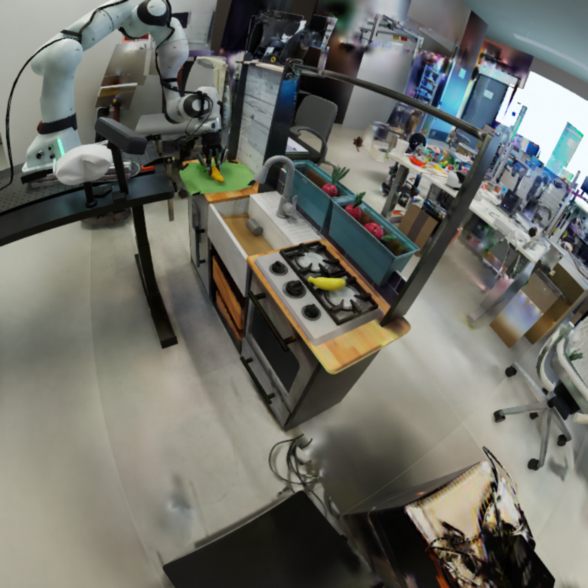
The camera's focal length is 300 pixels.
**Please tell me whether pixel (x=52, y=86) or pixel (x=138, y=317) is farther from the camera.**
Pixel (x=138, y=317).

**From where the camera is, is pixel (x=488, y=318) the more distant one compared to pixel (x=240, y=262)? True or false?**
True.

**Can you tell me whether the work chair located at (x=566, y=396) or pixel (x=156, y=240) is closer to the camera?**
The work chair located at (x=566, y=396).

**What depth would a depth sensor at the camera report for pixel (x=579, y=325)?**
Approximately 33.1 inches.

